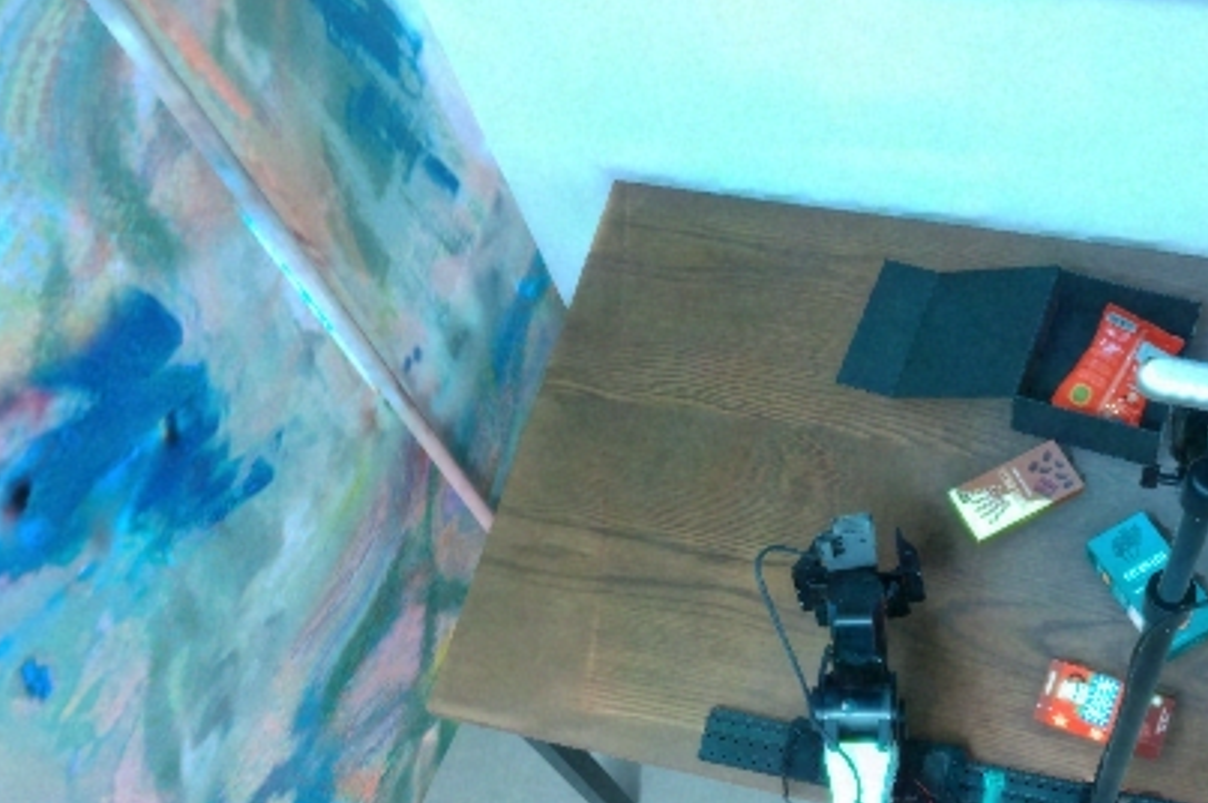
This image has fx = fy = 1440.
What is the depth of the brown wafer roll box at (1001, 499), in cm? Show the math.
Actual size ~ 14.9 cm
Opposite edges: (962, 520), (1069, 464)
Apparent size = sqrt((1069 - 962)**2 + (520 - 464)**2) = 121 px
Distance from the camera = focal length * actual size / apparent size = 1440 * 14.9 / 121 = 177.3 cm
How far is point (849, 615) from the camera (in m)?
1.393
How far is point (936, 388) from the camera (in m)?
1.813
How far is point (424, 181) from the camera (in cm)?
199.3
